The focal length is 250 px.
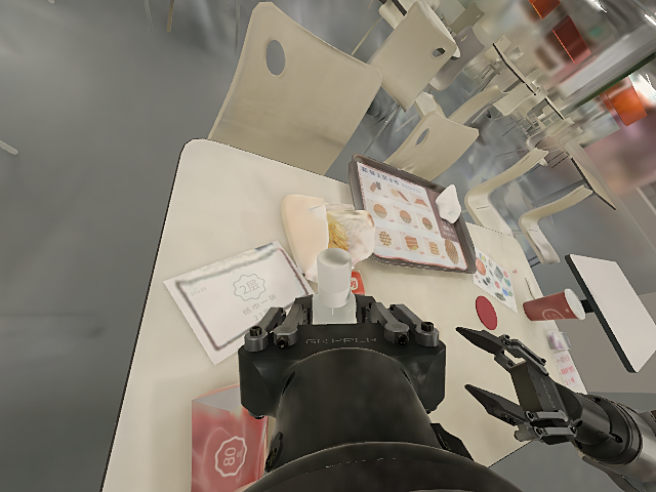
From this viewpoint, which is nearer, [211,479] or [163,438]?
[211,479]

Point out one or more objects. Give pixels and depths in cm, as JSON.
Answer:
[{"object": "chair", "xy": [484, 217], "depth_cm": 178.4}, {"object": "colourful flyer", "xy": [484, 275], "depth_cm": 76.4}, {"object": "printed tray liner", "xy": [393, 206], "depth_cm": 64.3}, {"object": "cream food wrapper", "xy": [305, 245], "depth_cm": 41.5}, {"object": "white napkin", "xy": [451, 201], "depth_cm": 75.7}]

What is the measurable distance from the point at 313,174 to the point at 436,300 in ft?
1.327

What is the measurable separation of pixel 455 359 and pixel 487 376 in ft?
0.368

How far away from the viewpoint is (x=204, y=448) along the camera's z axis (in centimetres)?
25.0

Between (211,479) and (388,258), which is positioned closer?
(211,479)

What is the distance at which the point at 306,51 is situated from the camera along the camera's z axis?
58.1 cm

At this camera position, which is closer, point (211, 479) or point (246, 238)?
point (211, 479)

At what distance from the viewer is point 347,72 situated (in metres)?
0.640

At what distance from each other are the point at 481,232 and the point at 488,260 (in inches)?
4.46

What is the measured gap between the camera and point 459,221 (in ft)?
2.539

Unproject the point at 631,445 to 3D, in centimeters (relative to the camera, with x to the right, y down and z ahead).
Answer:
(32.5, 21.3, 27.2)

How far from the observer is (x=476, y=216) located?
1.713m

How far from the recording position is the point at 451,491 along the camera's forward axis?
0.102ft

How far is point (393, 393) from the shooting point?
0.221 feet

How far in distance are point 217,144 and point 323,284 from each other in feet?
1.261

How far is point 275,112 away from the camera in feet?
2.226

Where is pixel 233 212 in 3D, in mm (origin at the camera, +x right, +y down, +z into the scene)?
(-153, -54, 409)
